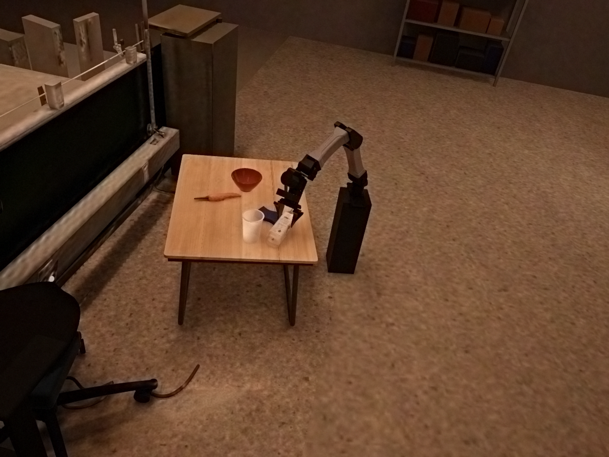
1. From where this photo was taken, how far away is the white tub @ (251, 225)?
From where the picture was taken, the white tub @ (251, 225) is about 1.86 meters away.
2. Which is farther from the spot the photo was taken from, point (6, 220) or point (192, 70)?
As for point (6, 220) and point (192, 70), the farther away is point (192, 70).
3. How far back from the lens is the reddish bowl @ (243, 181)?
The estimated depth of the reddish bowl @ (243, 181) from the camera is 2.26 meters.
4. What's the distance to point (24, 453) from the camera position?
In camera coordinates, point (24, 453) has a depth of 1.08 meters.
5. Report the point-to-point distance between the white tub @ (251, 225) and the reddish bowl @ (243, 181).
The distance from the white tub @ (251, 225) to the reddish bowl @ (243, 181) is 0.46 meters.
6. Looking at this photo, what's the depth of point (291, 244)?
Relative to the camera, point (291, 244) sits at a depth of 1.95 meters.
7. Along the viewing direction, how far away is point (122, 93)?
The distance from the camera to point (122, 93) is 2.35 meters.
